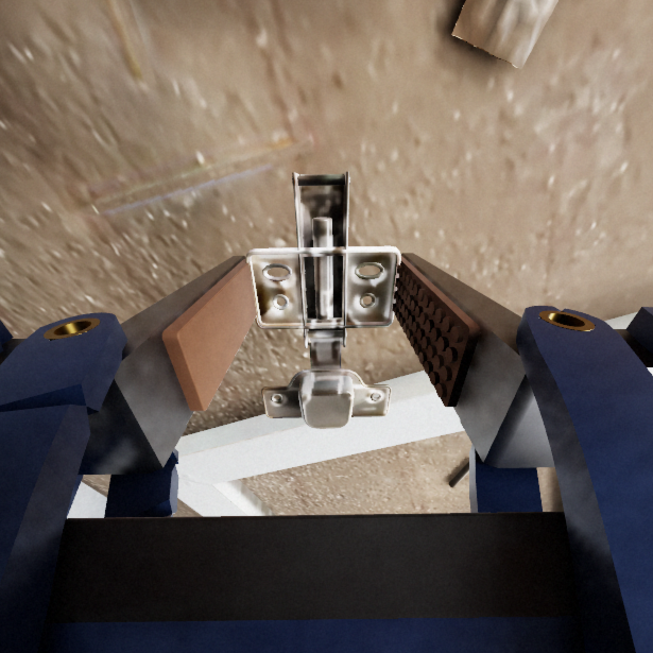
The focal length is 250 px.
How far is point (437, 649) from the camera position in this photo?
0.044 feet

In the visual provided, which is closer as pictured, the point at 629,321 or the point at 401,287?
the point at 401,287

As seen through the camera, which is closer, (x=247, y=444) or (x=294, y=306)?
(x=294, y=306)

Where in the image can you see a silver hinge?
[315,267]

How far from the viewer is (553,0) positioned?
83mm

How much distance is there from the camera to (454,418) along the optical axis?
173mm

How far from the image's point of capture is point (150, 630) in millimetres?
14

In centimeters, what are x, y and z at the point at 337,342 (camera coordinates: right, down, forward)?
(0.5, 0.6, 10.9)

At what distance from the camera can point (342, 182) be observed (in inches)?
3.08

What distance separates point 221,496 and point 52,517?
0.906ft

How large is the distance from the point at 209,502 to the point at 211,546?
294 millimetres

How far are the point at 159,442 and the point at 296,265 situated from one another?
0.06 meters

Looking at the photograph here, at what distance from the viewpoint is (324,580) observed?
0.02m

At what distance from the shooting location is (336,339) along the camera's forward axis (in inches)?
4.26

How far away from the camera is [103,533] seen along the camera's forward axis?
18mm

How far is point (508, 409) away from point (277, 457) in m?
0.20

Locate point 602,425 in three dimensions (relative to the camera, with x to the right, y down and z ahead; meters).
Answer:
(0.022, 0.008, 0.020)

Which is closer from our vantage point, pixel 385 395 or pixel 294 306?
pixel 294 306
